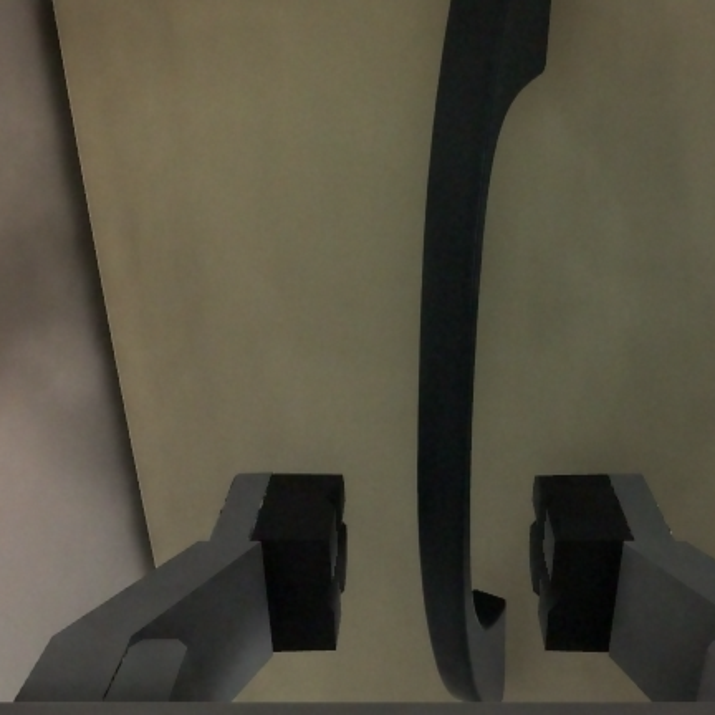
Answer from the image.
**Question:** How much do the fingers need to go left or right to get in line with pixel column 237, row 206 in cm? Just the number. Positive means right.
**Answer:** -3.3

**Question:** Using the camera on the wrist, should the hand be nudged up or down to point right at pixel column 237, row 206?
**Answer:** up

**Question:** Estimate the left/right move needed to align the gripper with pixel column 535, row 378. (Unit: cm) Just the number. Positive means right.
**Answer:** 1.5

**Question:** Which way and how far, on each of its three axes, should the hand travel to reach pixel column 416, row 71 in cm? Just the number. Use signs: + is right and down and forward.
**Answer:** -0.3, -5.9, 2.0

**Question:** How far does the arm still need to advance before the fingertips are even with pixel column 237, row 206 in cm? Just the number.
**Answer:** 3.3

